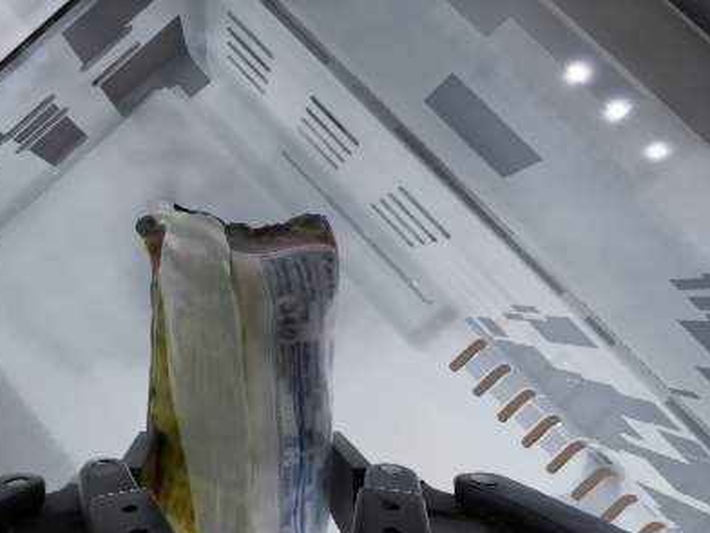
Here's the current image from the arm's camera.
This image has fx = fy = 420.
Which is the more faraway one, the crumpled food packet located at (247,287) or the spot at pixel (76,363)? The spot at pixel (76,363)
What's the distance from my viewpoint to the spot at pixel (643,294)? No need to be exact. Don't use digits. Fifteen centimetres
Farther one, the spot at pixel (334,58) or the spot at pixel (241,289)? The spot at pixel (334,58)
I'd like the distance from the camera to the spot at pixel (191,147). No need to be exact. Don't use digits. Twenty centimetres
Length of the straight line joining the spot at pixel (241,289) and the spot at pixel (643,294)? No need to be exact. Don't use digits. Eleven centimetres
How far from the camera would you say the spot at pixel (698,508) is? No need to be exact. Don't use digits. Twenty-two centimetres
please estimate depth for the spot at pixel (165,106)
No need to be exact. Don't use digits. Twenty centimetres
